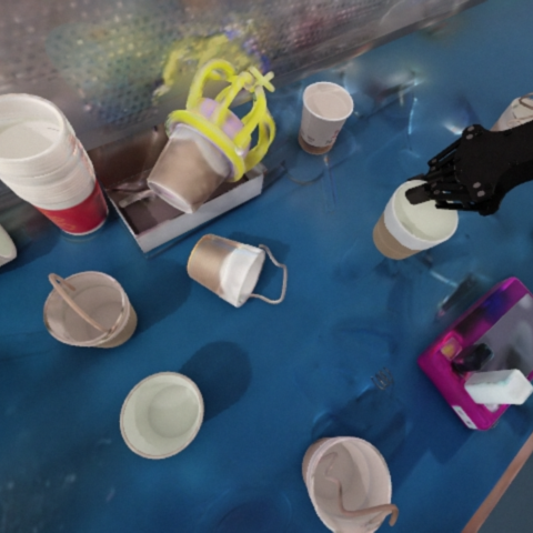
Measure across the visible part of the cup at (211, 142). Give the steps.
Actual span ≈ 18.9 cm
Opposite edges: (171, 205), (258, 71)
Apparent span = √((258 - 171)² + (205 - 71)²) = 160 px
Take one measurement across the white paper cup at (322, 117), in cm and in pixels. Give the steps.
Actual span ≈ 5.8 cm
Opposite edges: (302, 116), (345, 120)
Apparent span = √((345 - 302)² + (120 - 116)²) = 43 px
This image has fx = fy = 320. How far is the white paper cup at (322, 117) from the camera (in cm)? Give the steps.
Depth = focal length × actual span / apparent span = 320 × 5.8 / 43 = 43.2 cm
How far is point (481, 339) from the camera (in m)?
0.387
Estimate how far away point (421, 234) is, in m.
0.363
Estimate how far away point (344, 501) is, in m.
0.313
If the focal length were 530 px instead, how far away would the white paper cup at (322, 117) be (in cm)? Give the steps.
Depth = focal length × actual span / apparent span = 530 × 5.8 / 43 = 71.5 cm
